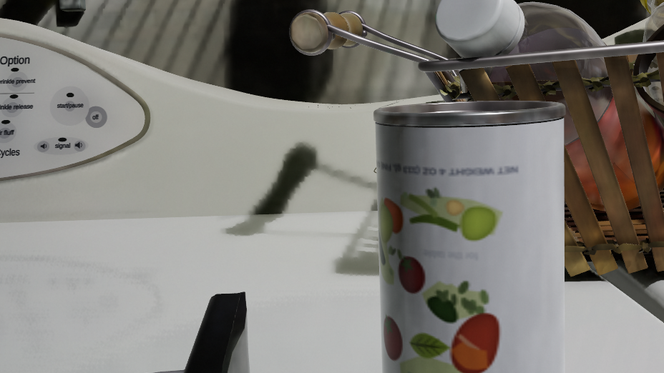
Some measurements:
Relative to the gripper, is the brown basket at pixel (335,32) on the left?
yes
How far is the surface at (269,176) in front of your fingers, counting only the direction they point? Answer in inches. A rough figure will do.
15 in
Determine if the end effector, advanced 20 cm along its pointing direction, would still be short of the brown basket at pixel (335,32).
yes
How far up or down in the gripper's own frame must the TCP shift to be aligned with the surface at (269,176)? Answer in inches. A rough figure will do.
down: 3 in
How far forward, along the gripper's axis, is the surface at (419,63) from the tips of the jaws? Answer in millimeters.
158 mm
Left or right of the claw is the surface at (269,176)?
left
